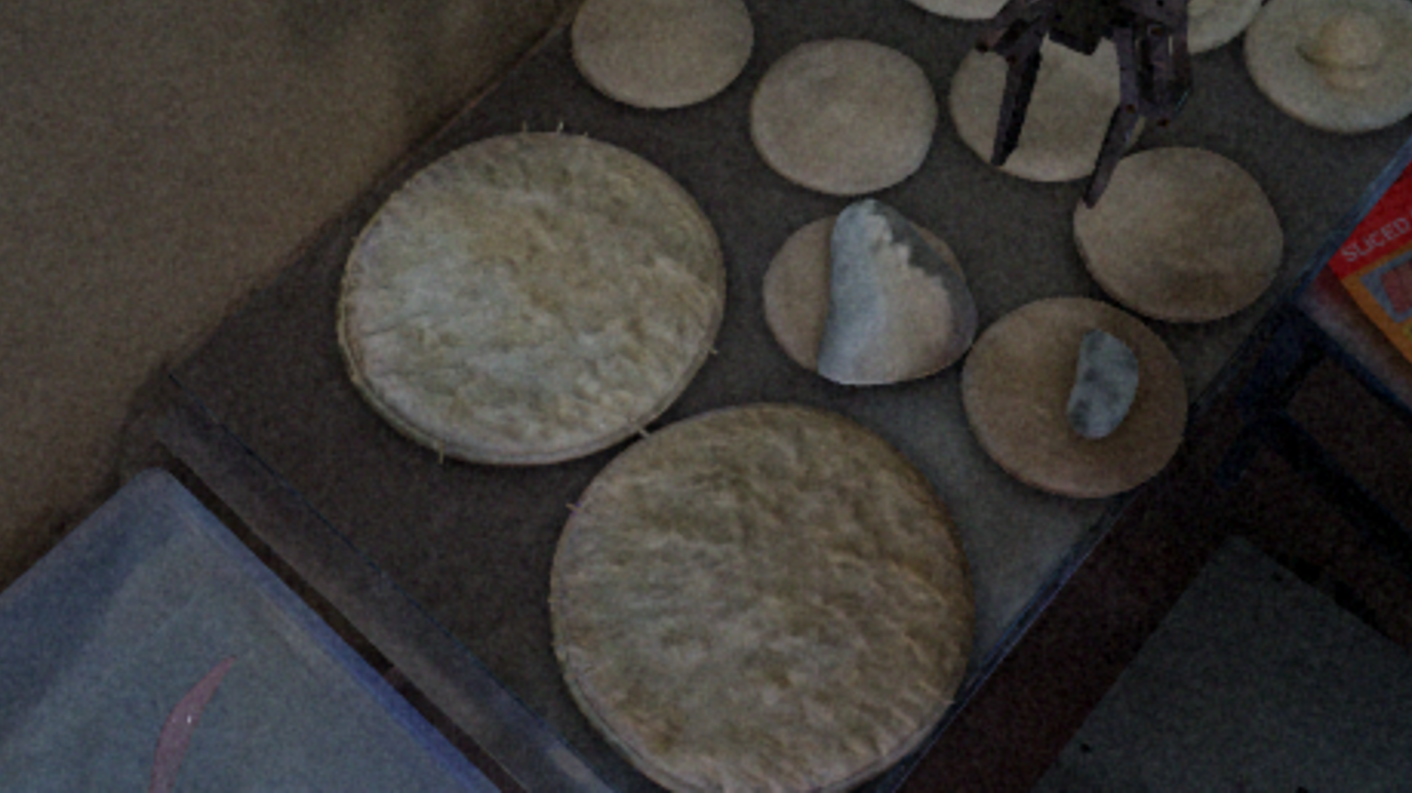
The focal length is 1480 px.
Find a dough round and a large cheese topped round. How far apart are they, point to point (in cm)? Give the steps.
Dough round: at (998, 391), depth ~ 106.6 cm
Large cheese topped round: at (795, 530), depth ~ 102.2 cm
Difference across the image ~ 17.7 cm
Depth difference = 106.6 - 102.2 = 4.4 cm
Total distance = sqrt(difference across the image**2 + depth difference**2) = sqrt(17.7**2 + 4.4**2) = 18.2 cm
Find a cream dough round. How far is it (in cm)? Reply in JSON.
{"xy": [1339, 59], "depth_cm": 117.6}
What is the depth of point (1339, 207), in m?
1.132
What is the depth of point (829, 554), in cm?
101.0
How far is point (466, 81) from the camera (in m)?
1.231
